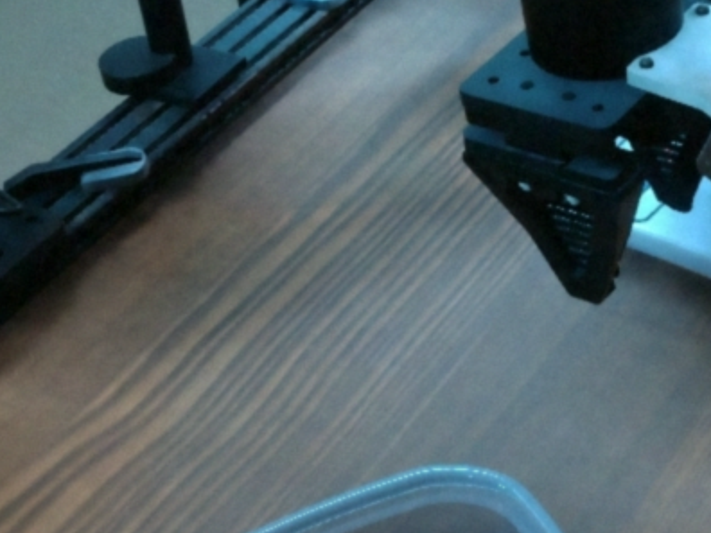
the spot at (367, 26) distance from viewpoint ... 41 in
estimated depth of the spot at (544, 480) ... 28 in
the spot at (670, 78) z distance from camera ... 21 in
